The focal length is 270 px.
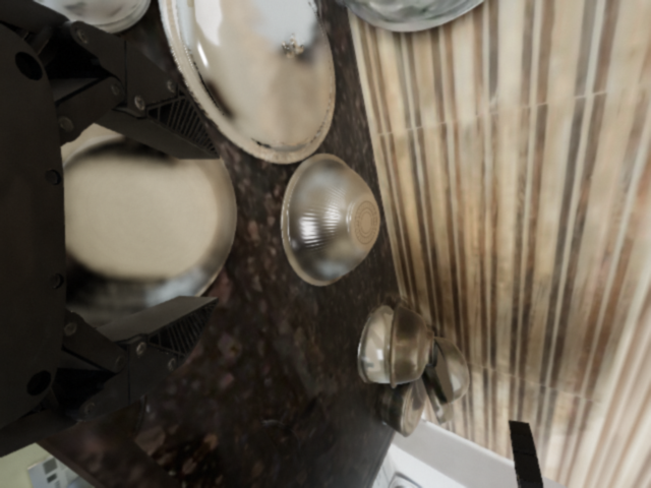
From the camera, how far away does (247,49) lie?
0.815 ft

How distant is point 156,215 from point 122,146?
0.135ft

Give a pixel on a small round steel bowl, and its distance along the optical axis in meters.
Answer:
[455, 384], 0.479 meters

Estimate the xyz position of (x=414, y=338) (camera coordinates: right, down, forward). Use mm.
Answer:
(155, 164, 478)

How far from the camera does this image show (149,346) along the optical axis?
118 millimetres

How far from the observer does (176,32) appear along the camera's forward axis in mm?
218

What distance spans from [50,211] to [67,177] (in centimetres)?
10.5

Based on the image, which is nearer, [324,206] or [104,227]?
[104,227]

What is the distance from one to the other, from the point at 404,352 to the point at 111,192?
1.509 ft

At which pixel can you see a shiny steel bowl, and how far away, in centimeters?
(377, 341), 48.3 centimeters

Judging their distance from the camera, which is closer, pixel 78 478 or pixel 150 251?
pixel 150 251

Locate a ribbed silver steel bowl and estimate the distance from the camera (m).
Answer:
(316, 201), 0.321 m

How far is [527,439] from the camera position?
1.281ft

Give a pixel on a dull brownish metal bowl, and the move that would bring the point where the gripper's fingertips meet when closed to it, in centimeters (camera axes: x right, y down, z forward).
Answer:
(412, 351), offset (22.9, 19.5, 28.0)

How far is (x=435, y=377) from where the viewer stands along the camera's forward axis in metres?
0.549

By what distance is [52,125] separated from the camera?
62 millimetres

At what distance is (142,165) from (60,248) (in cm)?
11.8

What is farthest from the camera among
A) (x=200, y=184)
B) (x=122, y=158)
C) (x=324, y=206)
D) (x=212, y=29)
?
(x=324, y=206)

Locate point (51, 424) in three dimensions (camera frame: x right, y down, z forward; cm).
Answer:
(-8.3, 5.4, 8.3)

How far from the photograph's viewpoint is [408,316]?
50.6 cm

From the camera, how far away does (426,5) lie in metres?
0.315
